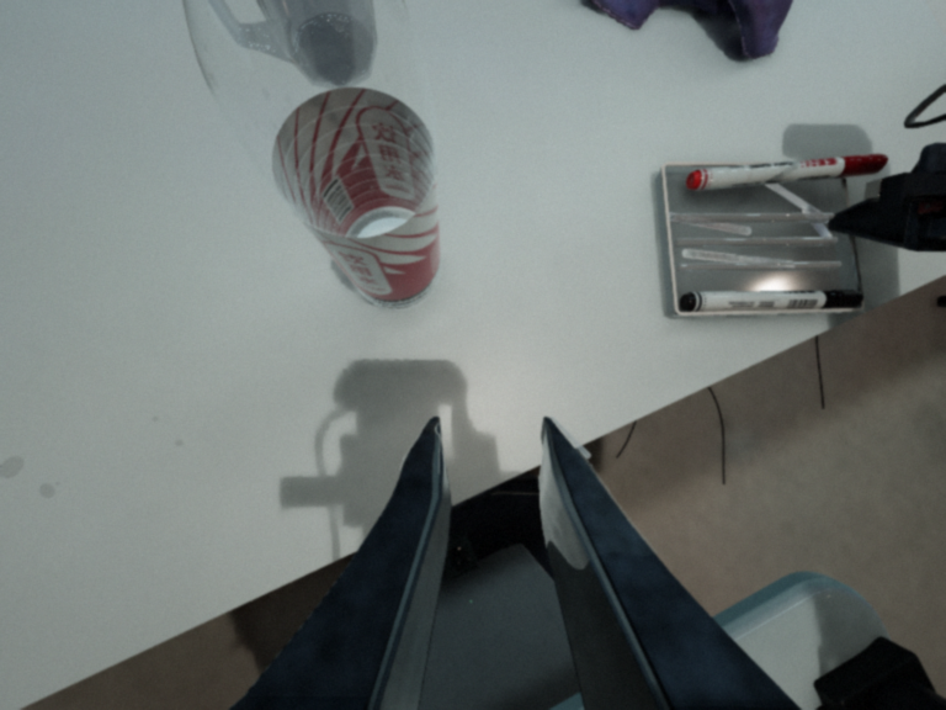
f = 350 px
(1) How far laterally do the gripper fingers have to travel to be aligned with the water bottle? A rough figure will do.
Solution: Left: 0.04 metres
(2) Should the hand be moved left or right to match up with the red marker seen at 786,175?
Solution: Right
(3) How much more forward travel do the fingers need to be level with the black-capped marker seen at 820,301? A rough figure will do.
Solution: 0.17 metres
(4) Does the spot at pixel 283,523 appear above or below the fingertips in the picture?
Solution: Below
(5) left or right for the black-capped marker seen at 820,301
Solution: Right
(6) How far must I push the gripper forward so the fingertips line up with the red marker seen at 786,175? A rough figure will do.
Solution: 0.24 metres
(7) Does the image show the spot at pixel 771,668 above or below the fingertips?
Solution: Below
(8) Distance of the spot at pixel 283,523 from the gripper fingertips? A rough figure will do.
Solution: 0.22 metres
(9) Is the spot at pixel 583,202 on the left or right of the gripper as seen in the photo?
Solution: Right
